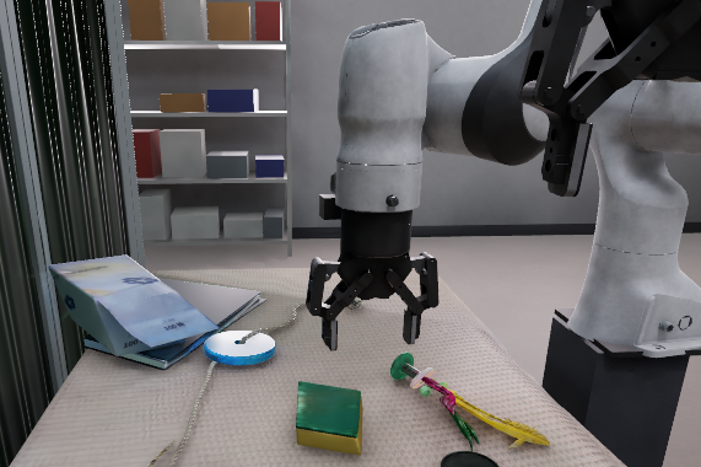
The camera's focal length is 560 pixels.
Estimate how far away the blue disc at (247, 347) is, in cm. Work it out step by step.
Physical size ≈ 10.2 cm
Opposite edges: (203, 347), (276, 347)
Apparent size = 276 - 203 = 73 px
Depth = focal length · physical size / apparent size = 560 · 10.2 / 73 = 78.2 cm
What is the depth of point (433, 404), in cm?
68.2
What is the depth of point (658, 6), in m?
0.264
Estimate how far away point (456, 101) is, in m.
0.531
